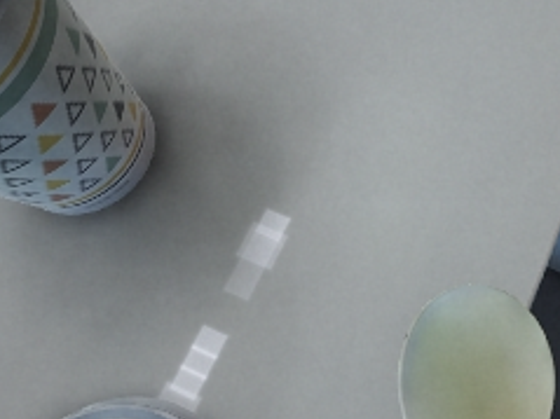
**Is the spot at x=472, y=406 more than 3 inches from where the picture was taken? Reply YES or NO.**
YES

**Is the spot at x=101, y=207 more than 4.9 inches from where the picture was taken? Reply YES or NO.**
YES

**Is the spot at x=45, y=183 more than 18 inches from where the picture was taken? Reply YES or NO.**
NO

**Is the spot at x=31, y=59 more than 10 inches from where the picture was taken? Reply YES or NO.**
NO

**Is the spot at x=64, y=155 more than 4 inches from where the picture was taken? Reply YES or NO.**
YES

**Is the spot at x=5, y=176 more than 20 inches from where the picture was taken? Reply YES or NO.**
NO

